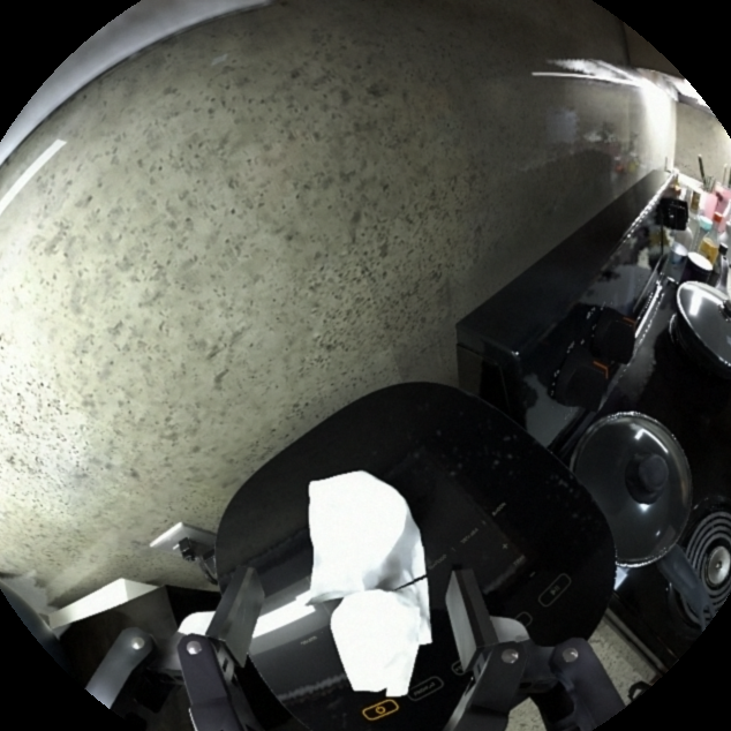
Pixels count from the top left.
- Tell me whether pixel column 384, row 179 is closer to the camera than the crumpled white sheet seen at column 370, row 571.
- No.
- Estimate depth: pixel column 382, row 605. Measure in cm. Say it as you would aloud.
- Thirteen centimetres.
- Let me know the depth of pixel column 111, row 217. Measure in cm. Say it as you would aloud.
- Ten centimetres.
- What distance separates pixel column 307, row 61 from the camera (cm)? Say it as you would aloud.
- Ten centimetres.
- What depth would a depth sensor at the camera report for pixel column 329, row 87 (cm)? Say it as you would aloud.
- Twelve centimetres.
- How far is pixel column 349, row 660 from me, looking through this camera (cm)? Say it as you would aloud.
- Eleven centimetres.
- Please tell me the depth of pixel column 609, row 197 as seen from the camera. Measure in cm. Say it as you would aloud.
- Thirty-eight centimetres.
